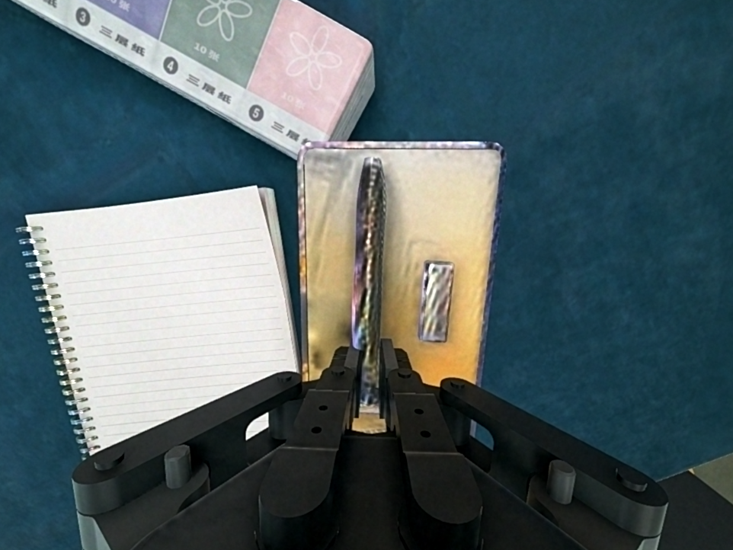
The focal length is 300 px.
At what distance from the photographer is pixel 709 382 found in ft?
0.723

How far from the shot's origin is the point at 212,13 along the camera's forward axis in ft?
0.533

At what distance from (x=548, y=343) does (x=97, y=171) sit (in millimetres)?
360

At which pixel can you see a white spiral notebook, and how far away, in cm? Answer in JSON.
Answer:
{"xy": [153, 335], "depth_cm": 23.0}

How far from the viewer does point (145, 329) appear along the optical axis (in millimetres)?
229

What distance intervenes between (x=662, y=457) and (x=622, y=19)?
320 mm

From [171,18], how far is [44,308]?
21.6 centimetres

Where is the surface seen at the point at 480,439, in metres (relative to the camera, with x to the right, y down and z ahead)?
(0.093, 0.133, 0.237)

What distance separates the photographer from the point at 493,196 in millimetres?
141

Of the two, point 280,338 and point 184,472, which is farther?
point 280,338

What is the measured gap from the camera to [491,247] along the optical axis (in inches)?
5.85

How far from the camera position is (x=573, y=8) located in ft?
0.632

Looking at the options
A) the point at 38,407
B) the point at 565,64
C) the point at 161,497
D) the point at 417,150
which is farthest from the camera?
the point at 38,407

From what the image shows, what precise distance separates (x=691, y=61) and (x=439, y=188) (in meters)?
0.208

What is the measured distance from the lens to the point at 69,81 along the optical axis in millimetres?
216

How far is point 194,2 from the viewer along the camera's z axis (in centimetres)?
16.2

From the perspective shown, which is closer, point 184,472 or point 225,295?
point 184,472

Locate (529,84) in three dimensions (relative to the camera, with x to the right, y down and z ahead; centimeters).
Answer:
(10.9, -12.7, 20.0)
